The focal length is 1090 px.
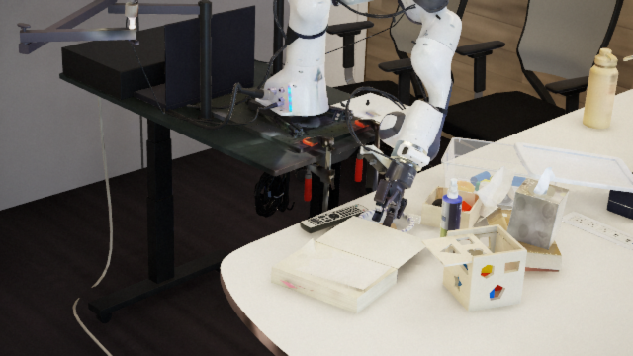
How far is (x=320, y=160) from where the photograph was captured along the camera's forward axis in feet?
10.181

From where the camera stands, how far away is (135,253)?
431.3 centimetres

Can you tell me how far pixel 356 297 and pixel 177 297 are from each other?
1.643m

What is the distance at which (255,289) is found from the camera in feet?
8.549

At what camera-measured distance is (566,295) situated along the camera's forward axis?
263.0cm

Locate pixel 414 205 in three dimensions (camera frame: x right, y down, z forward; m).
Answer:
(0.275, 0.076, 3.060)

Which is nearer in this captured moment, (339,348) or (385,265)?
(339,348)

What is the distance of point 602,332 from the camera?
248.0cm

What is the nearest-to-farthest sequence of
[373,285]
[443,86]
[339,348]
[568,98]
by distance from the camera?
[339,348] → [373,285] → [443,86] → [568,98]

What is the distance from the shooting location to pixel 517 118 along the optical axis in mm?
4488

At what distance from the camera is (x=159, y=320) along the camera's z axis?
12.687ft

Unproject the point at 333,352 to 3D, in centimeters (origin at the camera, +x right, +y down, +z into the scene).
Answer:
(3.7, 37.8, 237.0)

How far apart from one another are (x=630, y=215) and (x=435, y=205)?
54.9 cm

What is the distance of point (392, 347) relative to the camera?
239.5 centimetres

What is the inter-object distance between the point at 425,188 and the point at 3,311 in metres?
1.663

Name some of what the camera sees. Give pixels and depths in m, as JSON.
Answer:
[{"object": "wooden shape sorter box", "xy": [511, 254], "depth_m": 2.517}, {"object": "tissue box", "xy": [543, 216], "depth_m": 2.710}, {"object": "white bin lid", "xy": [603, 169], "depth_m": 3.086}, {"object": "thick book", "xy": [386, 238], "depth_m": 2.779}]

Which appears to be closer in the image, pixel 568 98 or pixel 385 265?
pixel 385 265

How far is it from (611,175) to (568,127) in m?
0.615
